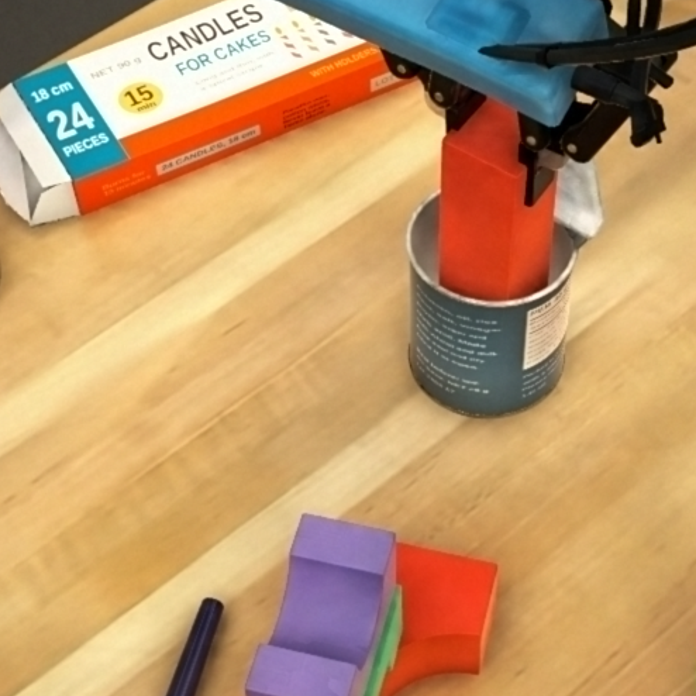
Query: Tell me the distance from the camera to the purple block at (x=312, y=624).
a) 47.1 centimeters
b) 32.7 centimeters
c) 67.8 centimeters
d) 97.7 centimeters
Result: c
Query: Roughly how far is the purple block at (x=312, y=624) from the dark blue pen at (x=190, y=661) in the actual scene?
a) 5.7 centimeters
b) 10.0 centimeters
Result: b
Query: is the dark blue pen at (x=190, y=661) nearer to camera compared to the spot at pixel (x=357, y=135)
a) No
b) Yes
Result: b
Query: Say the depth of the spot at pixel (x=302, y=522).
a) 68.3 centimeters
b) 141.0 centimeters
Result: a
